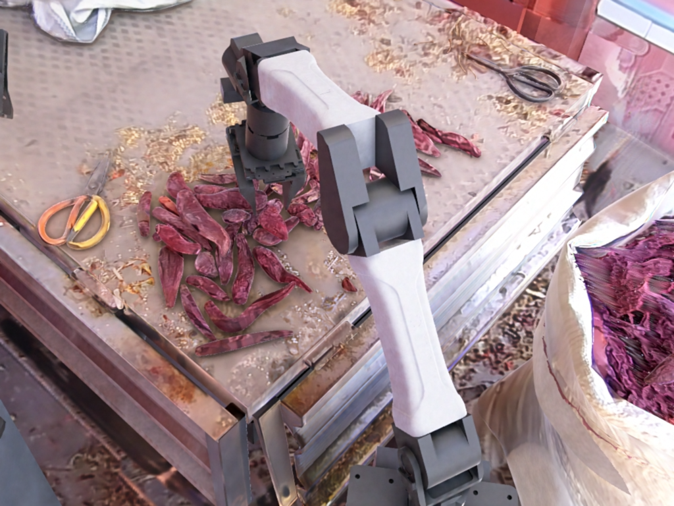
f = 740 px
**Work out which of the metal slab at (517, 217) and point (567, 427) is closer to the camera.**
point (567, 427)

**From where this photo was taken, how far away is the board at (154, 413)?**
1144 mm

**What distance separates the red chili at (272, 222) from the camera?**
1100 mm

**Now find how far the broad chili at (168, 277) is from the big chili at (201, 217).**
115 mm

